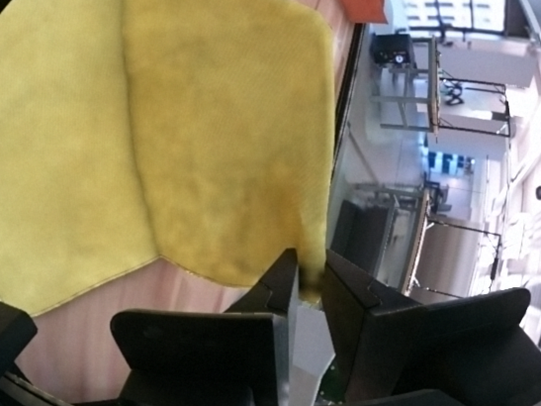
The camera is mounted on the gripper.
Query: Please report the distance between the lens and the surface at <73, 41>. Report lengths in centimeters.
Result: Approx. 11.9 cm.
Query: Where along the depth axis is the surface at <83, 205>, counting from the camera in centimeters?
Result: Approx. 15.4 cm.
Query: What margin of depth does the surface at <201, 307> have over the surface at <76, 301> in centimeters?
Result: Approx. 10.9 cm.
